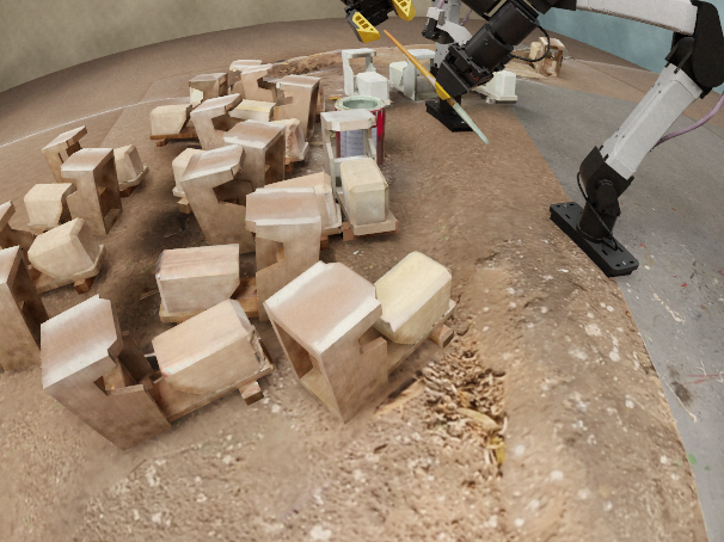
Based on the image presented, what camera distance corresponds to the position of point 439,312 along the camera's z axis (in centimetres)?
57.2

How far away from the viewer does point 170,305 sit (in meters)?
0.582

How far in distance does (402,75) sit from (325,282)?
1.186 metres

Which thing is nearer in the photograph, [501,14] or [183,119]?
[501,14]

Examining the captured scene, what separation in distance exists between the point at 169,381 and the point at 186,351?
4.2 cm

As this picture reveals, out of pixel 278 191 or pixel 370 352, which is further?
pixel 278 191

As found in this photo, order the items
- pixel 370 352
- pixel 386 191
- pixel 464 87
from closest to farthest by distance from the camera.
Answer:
pixel 370 352
pixel 464 87
pixel 386 191

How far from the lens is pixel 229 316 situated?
490 mm

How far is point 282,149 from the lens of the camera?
815 millimetres

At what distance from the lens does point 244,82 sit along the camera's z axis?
1145 millimetres

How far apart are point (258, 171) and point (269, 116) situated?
383 mm

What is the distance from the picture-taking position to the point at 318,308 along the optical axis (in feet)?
1.404

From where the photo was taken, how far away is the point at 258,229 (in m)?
0.517

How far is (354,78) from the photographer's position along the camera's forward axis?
1.404 m

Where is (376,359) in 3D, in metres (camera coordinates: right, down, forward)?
(0.017, 0.101, 0.479)

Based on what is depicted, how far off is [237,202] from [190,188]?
0.122m

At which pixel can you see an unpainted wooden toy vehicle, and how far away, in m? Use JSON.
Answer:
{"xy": [325, 350], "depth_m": 0.393}

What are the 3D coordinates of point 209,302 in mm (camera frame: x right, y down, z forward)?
(-223, 45, 599)
